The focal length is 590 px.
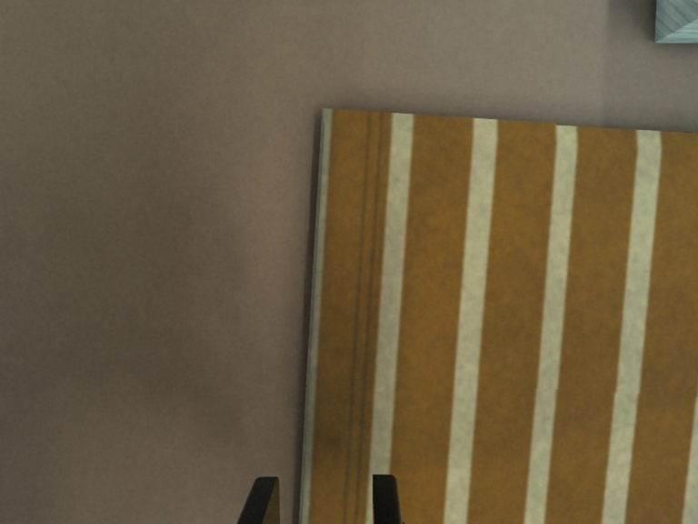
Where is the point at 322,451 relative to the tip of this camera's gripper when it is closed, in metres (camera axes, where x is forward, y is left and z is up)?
(0.034, 0.003, 0.005)

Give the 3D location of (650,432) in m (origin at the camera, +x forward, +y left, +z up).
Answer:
(0.191, -0.098, -0.055)

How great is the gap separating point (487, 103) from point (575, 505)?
0.14 m

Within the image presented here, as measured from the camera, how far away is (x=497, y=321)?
0.617 feet

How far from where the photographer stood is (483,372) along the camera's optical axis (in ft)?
0.62

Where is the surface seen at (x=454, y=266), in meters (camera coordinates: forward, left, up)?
(0.187, -0.034, -0.001)

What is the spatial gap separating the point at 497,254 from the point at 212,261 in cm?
9.3

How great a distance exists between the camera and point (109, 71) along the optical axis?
19.1 cm

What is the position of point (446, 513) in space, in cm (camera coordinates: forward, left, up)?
(19.3, -3.2, -8.3)

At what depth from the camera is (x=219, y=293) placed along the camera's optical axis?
0.20 m

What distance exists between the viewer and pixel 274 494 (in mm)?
149

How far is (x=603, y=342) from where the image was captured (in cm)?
18.9

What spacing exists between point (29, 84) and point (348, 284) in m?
0.12

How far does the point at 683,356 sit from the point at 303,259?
12.7 cm

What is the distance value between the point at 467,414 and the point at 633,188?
0.09 meters

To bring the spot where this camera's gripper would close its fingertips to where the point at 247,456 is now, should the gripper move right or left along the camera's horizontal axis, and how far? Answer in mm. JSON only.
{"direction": "left", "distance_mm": 29}

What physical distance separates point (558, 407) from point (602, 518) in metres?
0.04

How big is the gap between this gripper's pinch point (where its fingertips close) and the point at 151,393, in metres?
0.08

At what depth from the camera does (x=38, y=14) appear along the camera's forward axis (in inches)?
7.44

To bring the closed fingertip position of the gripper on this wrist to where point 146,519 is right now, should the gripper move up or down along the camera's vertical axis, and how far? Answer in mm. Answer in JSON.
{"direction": "down", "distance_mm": 22}

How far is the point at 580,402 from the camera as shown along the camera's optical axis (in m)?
0.19

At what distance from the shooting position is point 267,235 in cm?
19.5
